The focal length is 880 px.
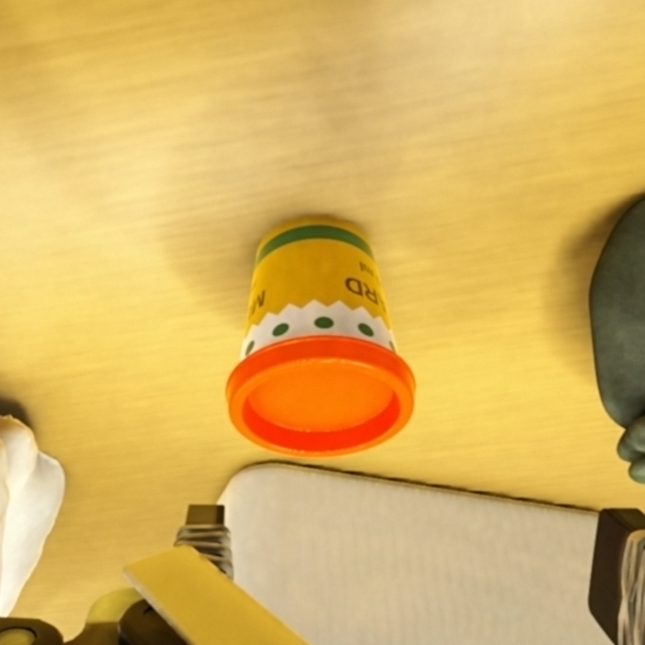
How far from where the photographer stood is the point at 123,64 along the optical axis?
0.702 feet

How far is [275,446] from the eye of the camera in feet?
0.814

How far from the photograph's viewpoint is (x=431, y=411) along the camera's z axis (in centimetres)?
34.3

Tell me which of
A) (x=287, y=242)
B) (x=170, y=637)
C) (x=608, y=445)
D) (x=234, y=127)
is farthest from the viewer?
(x=608, y=445)

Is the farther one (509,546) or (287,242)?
(509,546)

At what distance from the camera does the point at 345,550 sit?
35.0 cm

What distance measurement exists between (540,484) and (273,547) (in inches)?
5.14

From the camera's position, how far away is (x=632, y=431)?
0.252 metres

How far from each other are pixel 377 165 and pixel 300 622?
17.6cm

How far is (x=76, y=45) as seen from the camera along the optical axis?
20.9 cm

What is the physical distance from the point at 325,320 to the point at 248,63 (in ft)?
0.213

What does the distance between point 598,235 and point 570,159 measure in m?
0.034

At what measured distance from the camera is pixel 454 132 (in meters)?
0.235

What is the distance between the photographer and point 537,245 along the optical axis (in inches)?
10.64

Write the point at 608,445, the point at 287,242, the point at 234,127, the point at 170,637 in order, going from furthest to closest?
the point at 608,445 > the point at 287,242 > the point at 234,127 > the point at 170,637

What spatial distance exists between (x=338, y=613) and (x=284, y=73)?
206 millimetres

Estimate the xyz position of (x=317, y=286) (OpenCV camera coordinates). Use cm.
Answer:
(-0.1, -0.9, 23.5)

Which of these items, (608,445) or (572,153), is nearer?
(572,153)

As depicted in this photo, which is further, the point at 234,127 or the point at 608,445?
the point at 608,445

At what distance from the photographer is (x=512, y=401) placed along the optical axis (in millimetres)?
339

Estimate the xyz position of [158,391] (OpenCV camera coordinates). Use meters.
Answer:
(-0.061, 0.026, 0.325)

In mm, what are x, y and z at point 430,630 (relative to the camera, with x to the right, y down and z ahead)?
(43, 122, 340)

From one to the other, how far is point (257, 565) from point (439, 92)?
19.4 centimetres
